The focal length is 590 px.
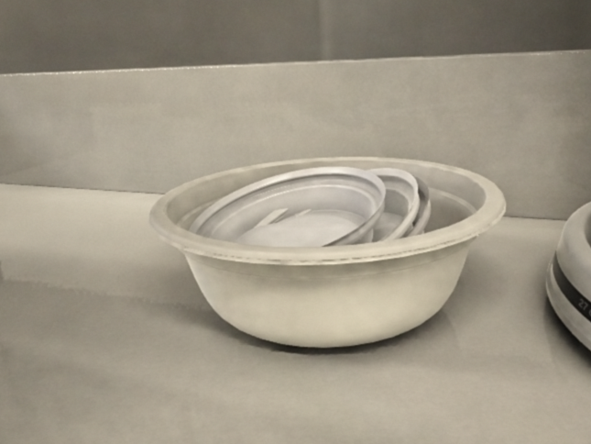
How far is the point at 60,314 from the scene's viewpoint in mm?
285

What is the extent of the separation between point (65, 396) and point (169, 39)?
32.9 centimetres

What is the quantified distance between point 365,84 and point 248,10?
4.40 inches

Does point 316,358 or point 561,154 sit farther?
point 561,154

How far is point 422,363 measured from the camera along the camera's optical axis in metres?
0.226

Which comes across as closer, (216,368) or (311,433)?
(311,433)

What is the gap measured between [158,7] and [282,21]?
11.0 cm

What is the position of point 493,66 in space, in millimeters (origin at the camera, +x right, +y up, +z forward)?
(122, 96, 361)

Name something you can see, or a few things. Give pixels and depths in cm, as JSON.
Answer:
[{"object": "white bowl", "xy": [342, 305], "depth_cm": 21.3}]

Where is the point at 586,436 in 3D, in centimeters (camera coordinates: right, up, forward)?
(8.9, -6.6, 18.2)

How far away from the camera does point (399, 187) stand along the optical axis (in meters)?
0.278

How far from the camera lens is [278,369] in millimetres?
228

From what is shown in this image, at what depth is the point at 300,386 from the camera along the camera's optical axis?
21.6 cm

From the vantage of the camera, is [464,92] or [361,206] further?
[464,92]

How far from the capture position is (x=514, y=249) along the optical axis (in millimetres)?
331

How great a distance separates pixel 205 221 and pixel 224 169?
0.594 feet

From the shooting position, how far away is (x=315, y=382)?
21.7 centimetres

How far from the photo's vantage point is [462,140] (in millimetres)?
382
